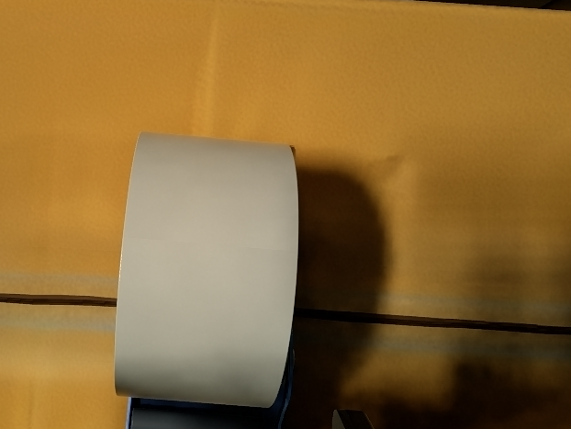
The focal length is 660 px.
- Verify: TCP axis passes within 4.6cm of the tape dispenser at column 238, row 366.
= Yes
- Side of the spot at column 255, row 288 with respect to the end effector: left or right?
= right
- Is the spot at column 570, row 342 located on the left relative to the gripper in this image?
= No
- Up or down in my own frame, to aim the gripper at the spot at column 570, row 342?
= down
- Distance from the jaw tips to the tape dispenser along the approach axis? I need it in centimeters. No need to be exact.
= 3
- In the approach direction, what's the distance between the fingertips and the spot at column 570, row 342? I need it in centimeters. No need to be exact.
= 11
